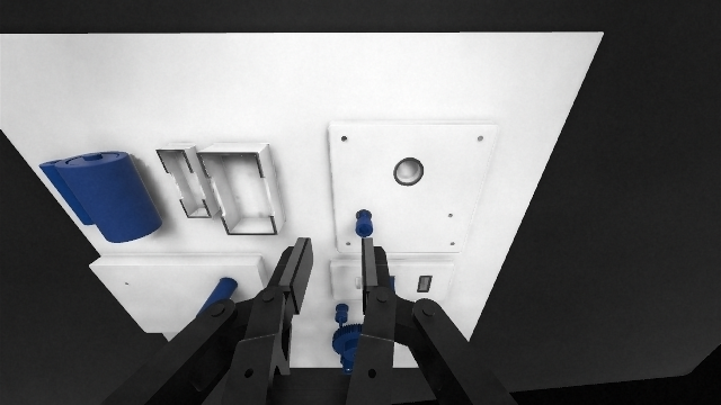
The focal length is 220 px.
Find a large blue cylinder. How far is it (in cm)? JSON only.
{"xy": [122, 201], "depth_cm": 14.9}
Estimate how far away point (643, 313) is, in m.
0.263
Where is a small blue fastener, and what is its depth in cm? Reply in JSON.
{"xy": [361, 228], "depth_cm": 16.5}
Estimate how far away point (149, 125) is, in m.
0.149
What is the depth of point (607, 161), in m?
0.169
